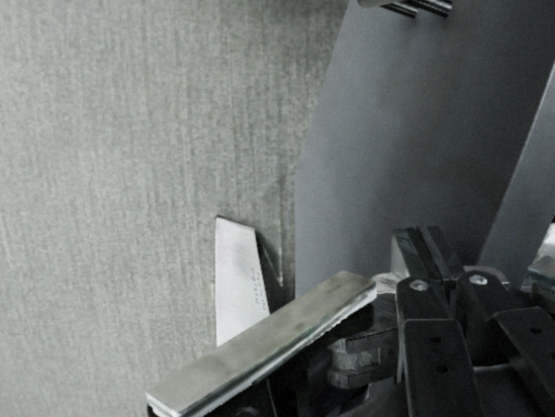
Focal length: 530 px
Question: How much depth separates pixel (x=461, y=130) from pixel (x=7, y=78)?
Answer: 0.756 m

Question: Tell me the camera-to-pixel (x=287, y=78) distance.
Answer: 0.941 m

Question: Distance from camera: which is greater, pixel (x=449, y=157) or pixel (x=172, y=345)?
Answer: pixel (x=172, y=345)

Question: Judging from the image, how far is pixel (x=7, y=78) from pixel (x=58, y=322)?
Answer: 0.548 m

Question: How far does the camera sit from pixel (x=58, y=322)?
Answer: 1.136 m

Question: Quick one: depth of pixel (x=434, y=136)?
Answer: 0.226 m

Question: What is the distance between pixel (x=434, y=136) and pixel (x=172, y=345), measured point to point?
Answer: 1.022 m

